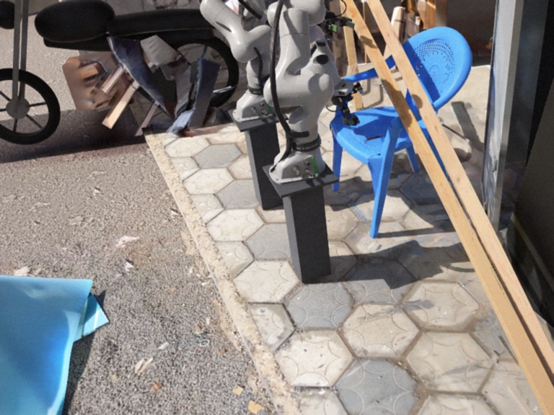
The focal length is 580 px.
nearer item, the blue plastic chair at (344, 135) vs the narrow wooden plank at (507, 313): the narrow wooden plank
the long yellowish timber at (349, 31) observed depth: 3.7 meters
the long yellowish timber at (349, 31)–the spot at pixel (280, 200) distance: 1.4 meters
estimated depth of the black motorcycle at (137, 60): 3.7 meters
